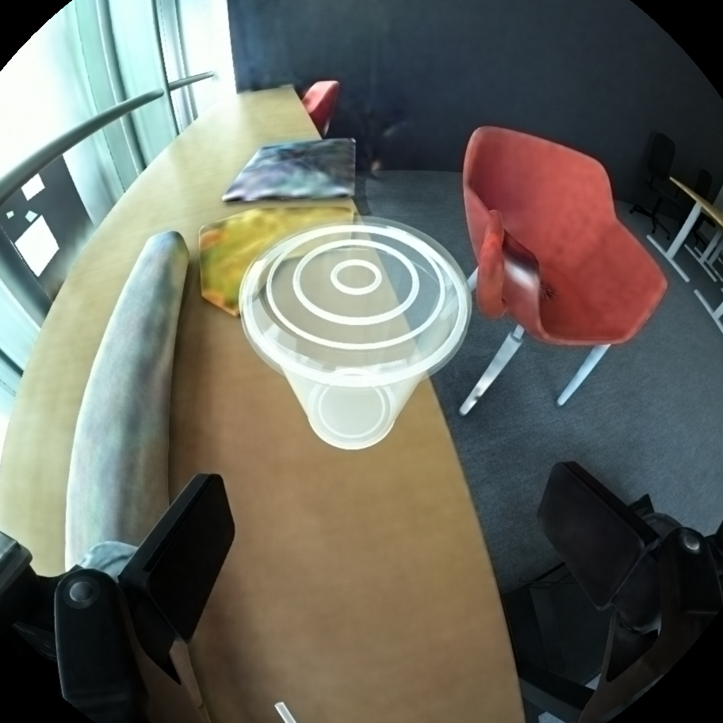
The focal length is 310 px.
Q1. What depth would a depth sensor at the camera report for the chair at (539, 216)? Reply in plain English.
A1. The chair at (539, 216) lies at roughly 79.9 centimeters from the camera.

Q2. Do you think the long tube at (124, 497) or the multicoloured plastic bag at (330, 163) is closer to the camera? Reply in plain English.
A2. Measured from the camera, the closer of the long tube at (124, 497) and the multicoloured plastic bag at (330, 163) is the long tube.

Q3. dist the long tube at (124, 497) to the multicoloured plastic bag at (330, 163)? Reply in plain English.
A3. The direct distance between the long tube at (124, 497) and the multicoloured plastic bag at (330, 163) works out to 52.8 centimeters.

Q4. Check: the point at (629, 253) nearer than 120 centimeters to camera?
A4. Yep

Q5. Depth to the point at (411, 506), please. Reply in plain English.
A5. The camera sees the point at (411, 506) at a depth of 18.4 centimeters.

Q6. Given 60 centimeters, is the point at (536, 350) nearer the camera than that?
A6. Nope

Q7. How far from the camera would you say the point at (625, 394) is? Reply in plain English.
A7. The point at (625, 394) appears at a camera distance of 103.6 centimeters.

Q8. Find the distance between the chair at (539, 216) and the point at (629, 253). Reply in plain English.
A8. The real-world distance between the chair at (539, 216) and the point at (629, 253) is approximately 31.6 centimeters.

